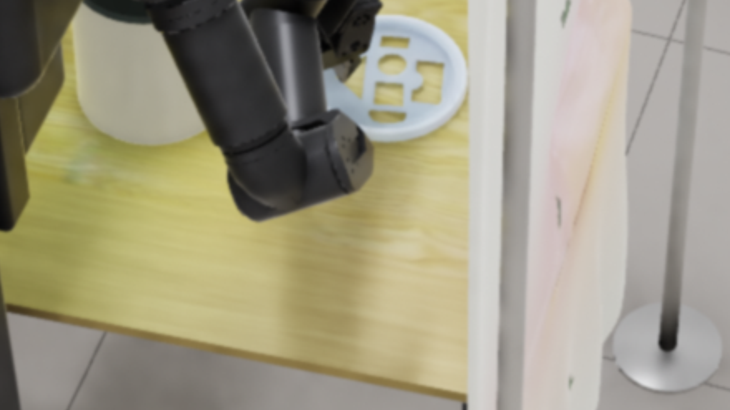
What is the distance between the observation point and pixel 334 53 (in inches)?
153.86

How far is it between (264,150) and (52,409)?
1.303 m

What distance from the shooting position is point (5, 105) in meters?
3.516

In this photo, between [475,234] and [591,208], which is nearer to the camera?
[475,234]

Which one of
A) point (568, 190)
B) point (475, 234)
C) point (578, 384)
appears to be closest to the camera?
point (475, 234)

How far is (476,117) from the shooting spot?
3043mm

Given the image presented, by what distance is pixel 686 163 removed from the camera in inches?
175.04

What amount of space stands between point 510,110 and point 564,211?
96.8 cm

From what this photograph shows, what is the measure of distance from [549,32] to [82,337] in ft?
5.027

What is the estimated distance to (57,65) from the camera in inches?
143.86

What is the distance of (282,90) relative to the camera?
12.028 ft

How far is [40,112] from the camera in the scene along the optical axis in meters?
3.637

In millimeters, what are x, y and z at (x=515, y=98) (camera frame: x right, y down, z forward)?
(128, -90, 2934)

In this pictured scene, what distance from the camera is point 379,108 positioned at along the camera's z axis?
406.9 centimetres

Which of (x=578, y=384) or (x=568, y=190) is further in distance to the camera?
(x=578, y=384)

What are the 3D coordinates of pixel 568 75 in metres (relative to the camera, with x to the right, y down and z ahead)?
(0.229, -0.146, 3.881)

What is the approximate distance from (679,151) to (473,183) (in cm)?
135.9
